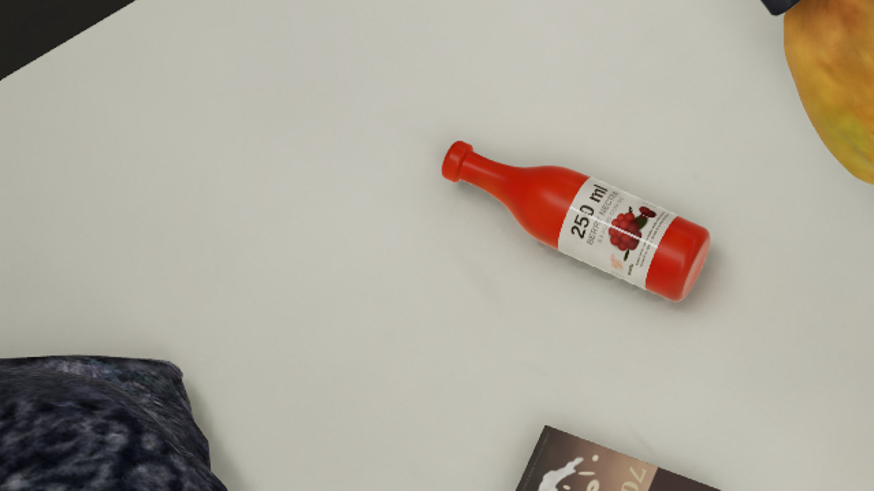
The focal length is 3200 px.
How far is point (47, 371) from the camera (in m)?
1.131
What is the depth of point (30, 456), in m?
1.058
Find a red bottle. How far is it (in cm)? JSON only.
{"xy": [554, 208], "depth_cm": 125.2}
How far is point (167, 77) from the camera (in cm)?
130.9
